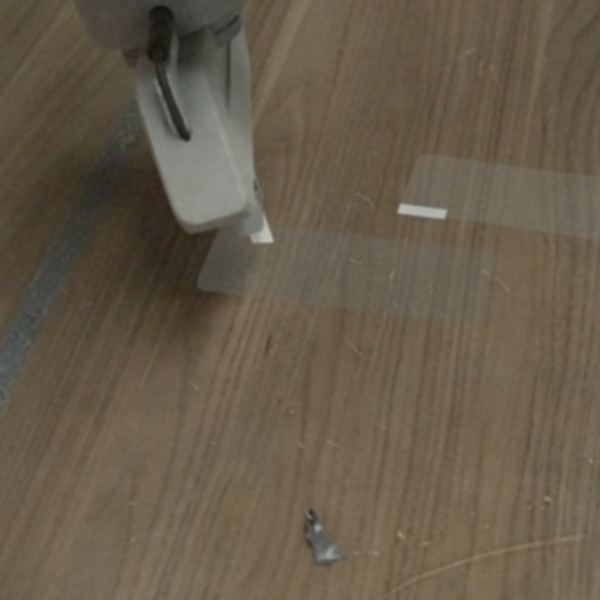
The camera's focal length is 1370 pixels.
Taking depth into account, what's the distance between the clear film strip near (405, 291) and the point at (420, 333)? Measure in centimetres.
=> 3.8 cm.
I want to know how far the point at (157, 407) is from the point at (344, 543). Measure in centimetres.
=> 13.1 cm.
Please estimate how far the point at (184, 452) lies from the point at (117, 437). Measure in centimetres.
=> 3.6 cm.
At what distance from the camera does the clear film strip near (405, 291) appear? Measure in centimetres.
=> 71.2 cm.
How far is the point at (184, 452) from me, looking through this camera? Measure in centimetres.
=> 68.1 cm.
Distance, the point at (486, 127) to the point at (589, 539)? Measure in centimetres.
=> 33.5 cm.
Which one is closer up, the point at (157, 407) or the point at (486, 127)?
=> The point at (157, 407).
